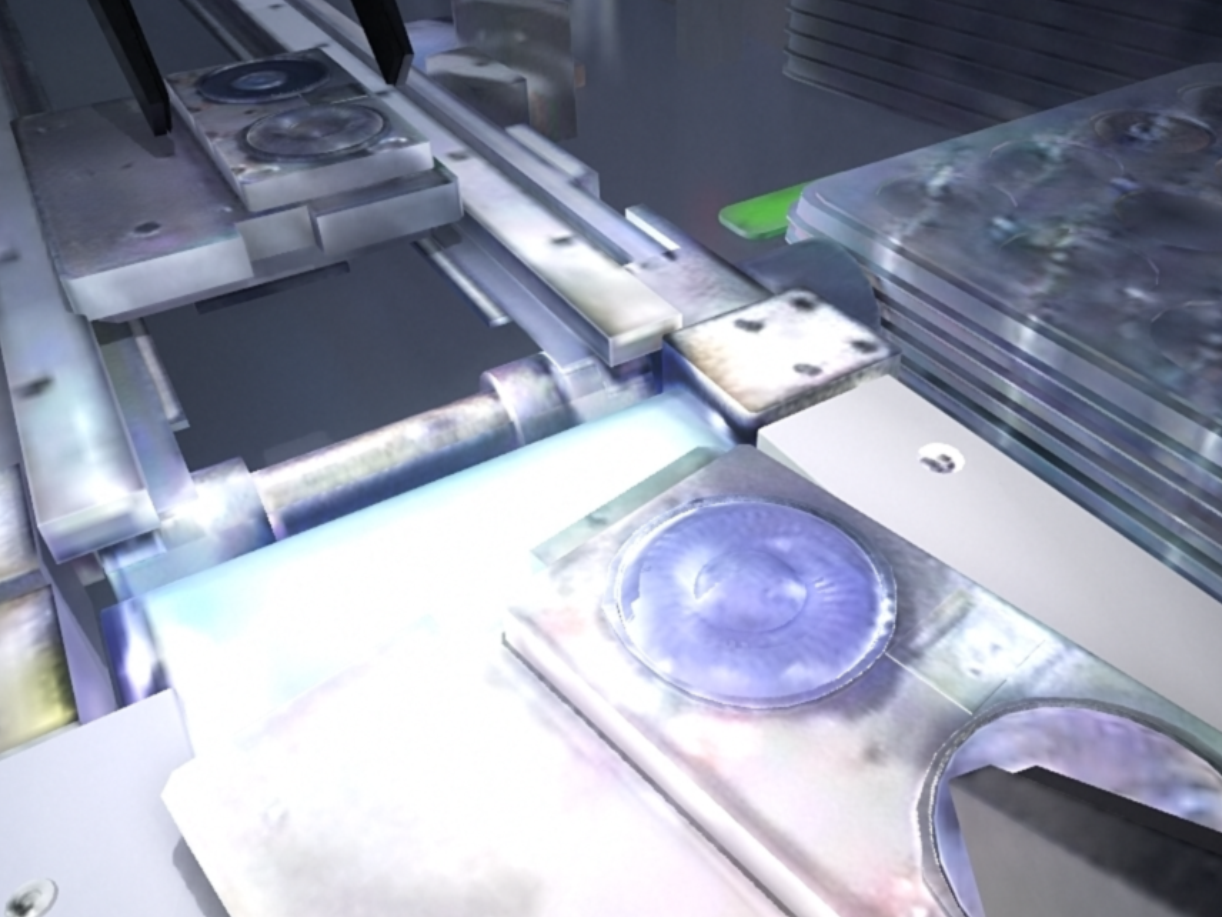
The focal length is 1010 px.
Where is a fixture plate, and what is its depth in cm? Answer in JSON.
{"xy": [229, 196], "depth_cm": 33.2}
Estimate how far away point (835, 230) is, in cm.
36.9
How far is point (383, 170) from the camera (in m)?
0.339
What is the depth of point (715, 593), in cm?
17.1
